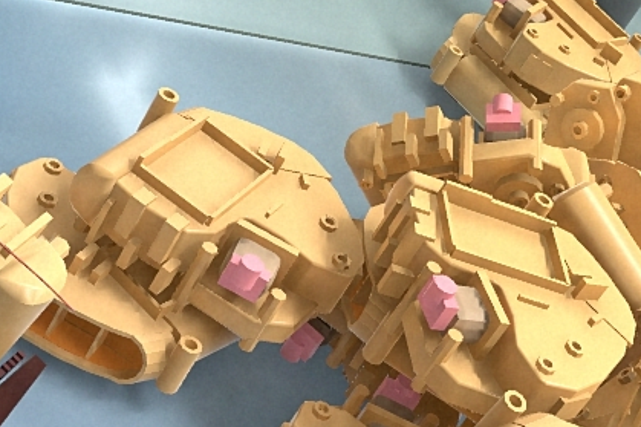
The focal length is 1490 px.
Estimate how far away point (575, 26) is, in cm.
67.4
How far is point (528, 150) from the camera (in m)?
0.503
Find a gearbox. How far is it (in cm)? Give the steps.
Location: (556, 337)
Edges: (379, 281), (636, 325)
Size in the image = √((636 - 379)² + (325 - 281)²) = 261 px
Physical size ≈ 8.0 cm
Distance = focal length · physical size / size in the image = 1490 · 8.0 / 261 = 45.7 cm
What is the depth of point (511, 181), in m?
0.506
